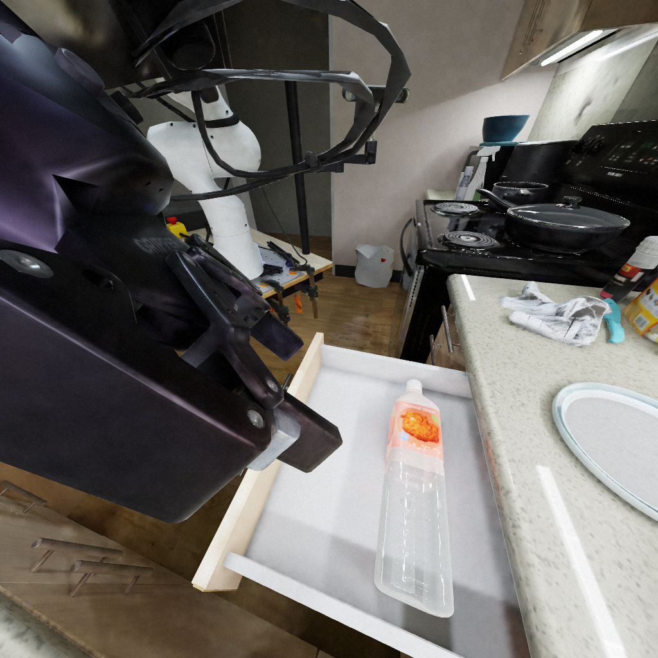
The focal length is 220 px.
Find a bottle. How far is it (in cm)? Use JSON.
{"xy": [422, 486], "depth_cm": 29.4}
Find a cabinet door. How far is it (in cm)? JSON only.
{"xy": [561, 22], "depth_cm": 82.7}
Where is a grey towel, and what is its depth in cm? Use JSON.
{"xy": [577, 322], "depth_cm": 43.0}
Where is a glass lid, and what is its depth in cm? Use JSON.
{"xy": [579, 216], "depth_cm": 57.7}
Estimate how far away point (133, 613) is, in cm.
35.7
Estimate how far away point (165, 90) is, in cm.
8.8
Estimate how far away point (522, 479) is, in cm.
26.0
